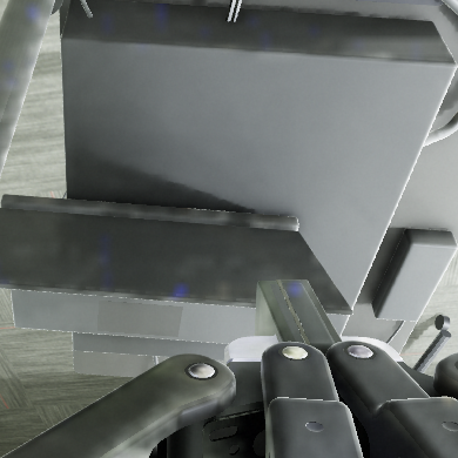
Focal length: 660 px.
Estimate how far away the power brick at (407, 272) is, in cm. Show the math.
Actual size ≈ 6.9 cm
Edges: (390, 264), (436, 285)
Size in pixels = sqrt((436 - 390)^2 + (285 - 264)^2) = 51 px
Depth = focal length * actual size / size in pixels = 660 * 6.9 / 51 = 89.3 cm
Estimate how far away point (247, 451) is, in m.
0.120
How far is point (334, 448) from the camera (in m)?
0.091
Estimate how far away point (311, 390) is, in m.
0.112
